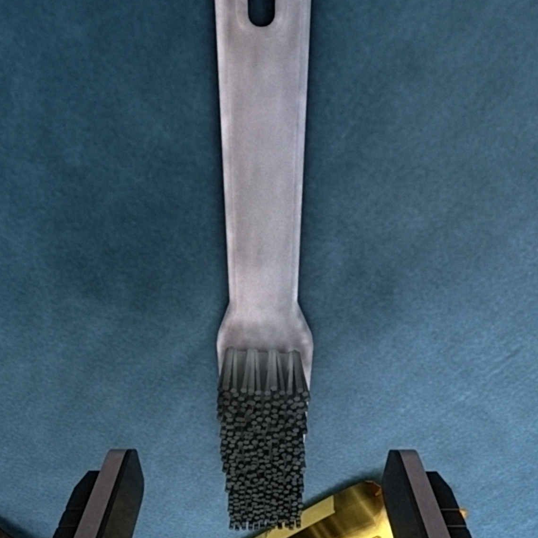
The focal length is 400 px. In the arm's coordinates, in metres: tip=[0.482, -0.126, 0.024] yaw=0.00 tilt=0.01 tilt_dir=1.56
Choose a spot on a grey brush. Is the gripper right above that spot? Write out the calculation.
Grey brush: at (255, 70)
Where the gripper would land: (263, 408)
Offset right in the picture ≈ -0.001 m
Offset up in the picture ≈ 0.103 m
Picture right, in the arm's axes = (cos(yaw), sin(yaw)) = (cos(0.00), sin(0.00)) = (1.000, 0.000)
Picture up, in the arm's axes = (-sin(yaw), cos(yaw)) = (0.000, 1.000)
Move = offset right · picture right + offset up · picture up = -0.001 · (1.000, 0.000) + 0.103 · (0.000, 1.000) = (-0.001, 0.103) m
Goal = tip + move = (0.482, -0.126) + (-0.001, 0.103) = (0.481, -0.023) m
Length of the move = √((-0.001)² + 0.103²) = 0.103 m
Lined up (within 0.02 m)? 0.103 ≥ 0.02, so no
